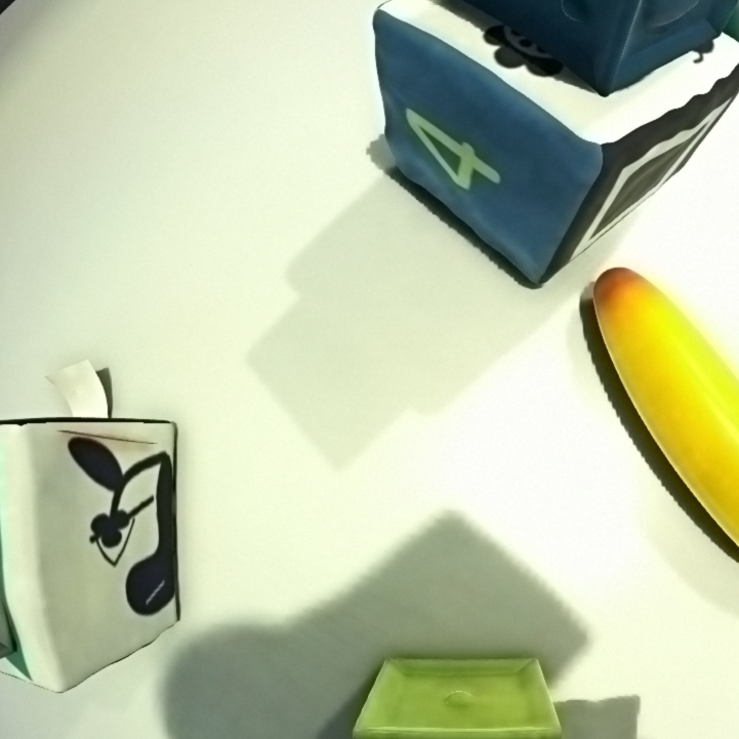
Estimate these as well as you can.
(1) How far away does the surface at column 335, row 281 sit from the point where this was shot? (Unit: millimeters)
Solution: 180 millimeters
(2) Depth of the surface at column 304, row 40 from the viewer? (Unit: millimeters)
Solution: 213 millimeters
(3) What's the camera's distance to the surface at column 37, row 498? (Unit: millimeters)
Solution: 110 millimeters
